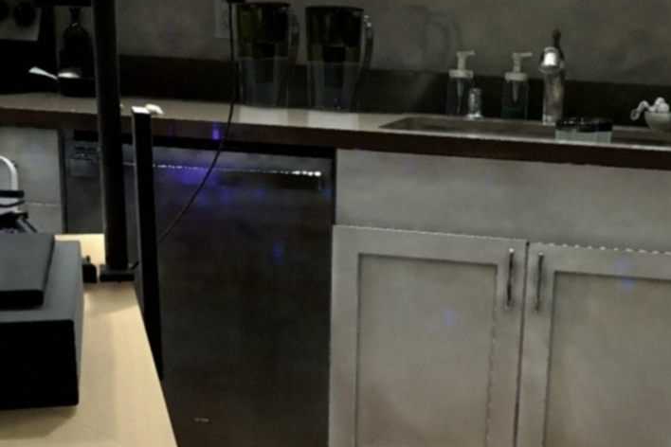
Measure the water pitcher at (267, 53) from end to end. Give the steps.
Physical span: about 25.7 cm
Opposite edges: (267, 1), (267, 107)
Span in the image = 107 - 1 = 106 px
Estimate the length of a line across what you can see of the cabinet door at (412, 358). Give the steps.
Physical span: about 42.0 cm
Opposite edges: (330, 353), (518, 365)
Span in the image = sqrt((518 - 330)^2 + (365 - 353)^2) = 188 px
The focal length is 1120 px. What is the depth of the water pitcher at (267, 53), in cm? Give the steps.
Distance = focal length * physical span / span in the image = 1120 * 25.7 / 106 = 271.5 cm
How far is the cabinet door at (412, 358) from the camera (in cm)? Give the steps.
Distance = focal length * physical span / span in the image = 1120 * 42.0 / 188 = 250.2 cm
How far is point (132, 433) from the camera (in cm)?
107.9
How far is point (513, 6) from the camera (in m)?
2.858
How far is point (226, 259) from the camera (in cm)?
247.0
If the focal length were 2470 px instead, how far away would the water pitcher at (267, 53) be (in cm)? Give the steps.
Distance = focal length * physical span / span in the image = 2470 * 25.7 / 106 = 598.9 cm
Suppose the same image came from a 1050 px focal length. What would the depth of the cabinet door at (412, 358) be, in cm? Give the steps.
Distance = focal length * physical span / span in the image = 1050 * 42.0 / 188 = 234.6 cm
